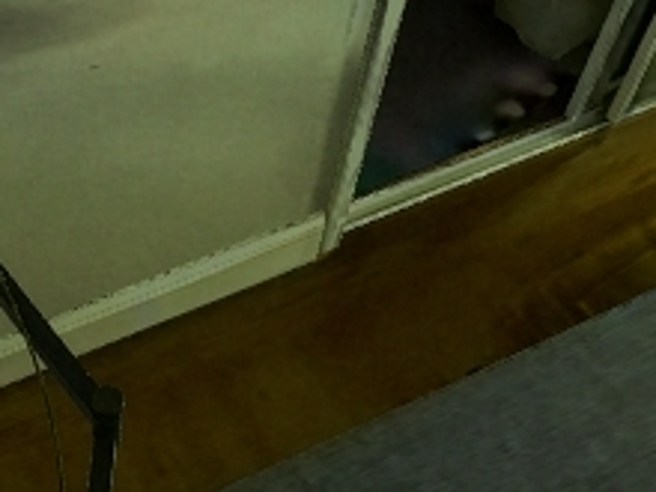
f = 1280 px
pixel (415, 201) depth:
2.81 metres
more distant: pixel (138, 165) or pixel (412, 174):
pixel (412, 174)
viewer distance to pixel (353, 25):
2.20 metres
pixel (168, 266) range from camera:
2.41 metres
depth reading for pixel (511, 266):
2.74 metres
